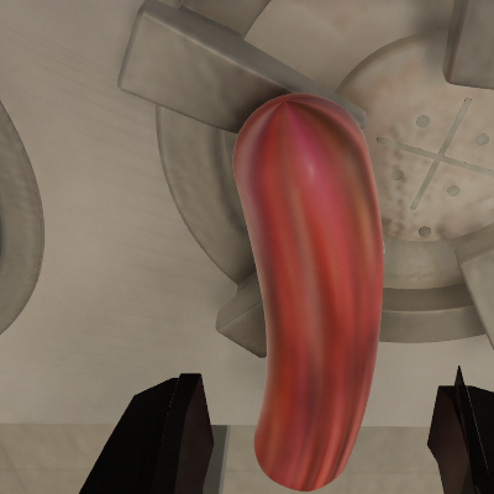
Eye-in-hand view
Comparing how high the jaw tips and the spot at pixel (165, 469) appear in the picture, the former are higher.
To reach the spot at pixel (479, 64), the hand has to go right.
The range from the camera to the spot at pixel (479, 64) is 0.118 m.
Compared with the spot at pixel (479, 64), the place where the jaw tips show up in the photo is lower.
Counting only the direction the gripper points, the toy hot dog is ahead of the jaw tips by 0.010 m.
